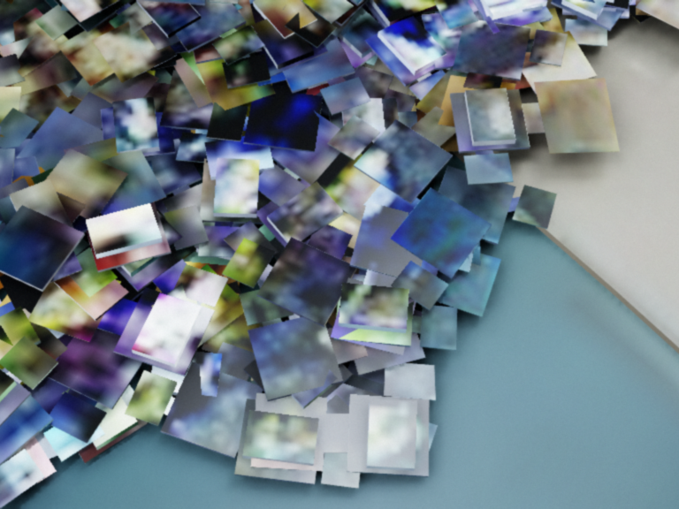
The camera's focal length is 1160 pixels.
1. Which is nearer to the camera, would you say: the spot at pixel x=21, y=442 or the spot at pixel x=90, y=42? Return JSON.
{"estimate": "spot at pixel x=21, y=442"}
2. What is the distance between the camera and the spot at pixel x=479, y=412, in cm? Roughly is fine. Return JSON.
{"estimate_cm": 18}
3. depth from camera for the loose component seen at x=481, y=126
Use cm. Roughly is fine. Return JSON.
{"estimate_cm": 20}
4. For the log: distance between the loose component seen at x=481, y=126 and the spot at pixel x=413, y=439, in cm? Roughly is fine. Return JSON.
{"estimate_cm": 6}
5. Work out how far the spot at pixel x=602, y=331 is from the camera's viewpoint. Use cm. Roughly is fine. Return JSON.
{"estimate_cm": 19}
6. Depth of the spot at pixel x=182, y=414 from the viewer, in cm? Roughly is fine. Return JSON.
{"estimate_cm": 18}
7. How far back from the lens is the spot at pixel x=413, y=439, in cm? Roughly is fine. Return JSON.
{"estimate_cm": 17}
